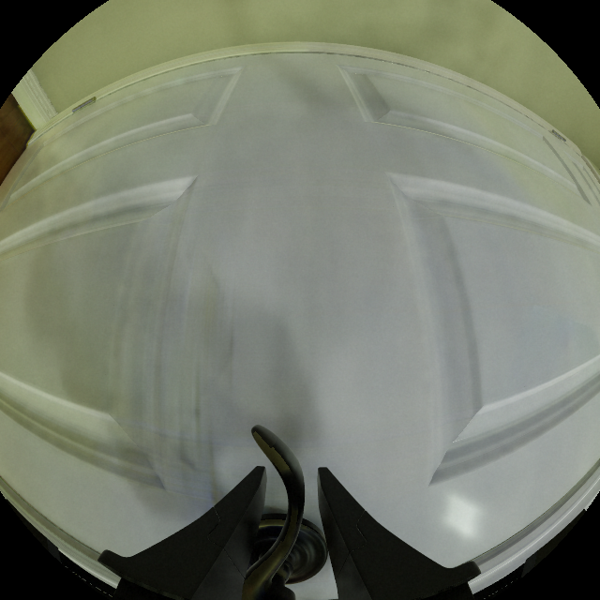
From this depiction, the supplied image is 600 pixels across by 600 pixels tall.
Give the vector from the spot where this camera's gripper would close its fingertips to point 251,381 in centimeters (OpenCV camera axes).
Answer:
(-2.5, -3.0, 4.5)

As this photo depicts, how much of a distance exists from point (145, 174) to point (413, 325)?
281 mm

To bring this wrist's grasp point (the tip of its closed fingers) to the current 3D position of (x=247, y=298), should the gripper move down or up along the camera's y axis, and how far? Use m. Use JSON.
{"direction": "up", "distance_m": 0.078}

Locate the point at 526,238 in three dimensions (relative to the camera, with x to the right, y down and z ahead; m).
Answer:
(0.246, -0.067, 0.179)

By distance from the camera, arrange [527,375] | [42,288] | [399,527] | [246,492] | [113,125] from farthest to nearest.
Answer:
[113,125] > [42,288] > [527,375] > [399,527] > [246,492]

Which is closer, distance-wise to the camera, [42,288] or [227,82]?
[42,288]

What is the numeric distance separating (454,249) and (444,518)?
0.208 metres

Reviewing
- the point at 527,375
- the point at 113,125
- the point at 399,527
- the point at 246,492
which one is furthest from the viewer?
the point at 113,125

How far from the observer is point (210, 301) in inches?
5.99

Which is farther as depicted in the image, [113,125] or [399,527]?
[113,125]

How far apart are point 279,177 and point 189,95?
28.0 cm

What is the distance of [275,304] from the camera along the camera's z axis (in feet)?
0.499

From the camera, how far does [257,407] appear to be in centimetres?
13.1

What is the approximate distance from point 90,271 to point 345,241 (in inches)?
8.56

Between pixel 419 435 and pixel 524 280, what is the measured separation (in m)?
0.175

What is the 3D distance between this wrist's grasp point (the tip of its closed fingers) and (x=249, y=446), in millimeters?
41

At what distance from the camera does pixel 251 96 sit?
0.816 feet

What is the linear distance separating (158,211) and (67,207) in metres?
0.164

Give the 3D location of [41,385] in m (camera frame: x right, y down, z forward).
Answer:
(-0.235, 0.078, 0.123)

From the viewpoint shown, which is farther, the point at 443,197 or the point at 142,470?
the point at 443,197

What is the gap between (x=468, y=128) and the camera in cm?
24.7

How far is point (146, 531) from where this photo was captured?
9.4 cm

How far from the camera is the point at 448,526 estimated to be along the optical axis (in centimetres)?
9.8

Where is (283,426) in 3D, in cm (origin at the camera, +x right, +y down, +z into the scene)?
(-0.9, 7.2, 12.8)

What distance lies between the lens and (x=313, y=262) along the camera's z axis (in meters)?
0.162

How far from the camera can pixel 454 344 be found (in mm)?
151

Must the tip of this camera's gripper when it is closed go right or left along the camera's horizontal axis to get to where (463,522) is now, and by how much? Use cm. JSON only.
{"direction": "right", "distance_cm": 12.5}
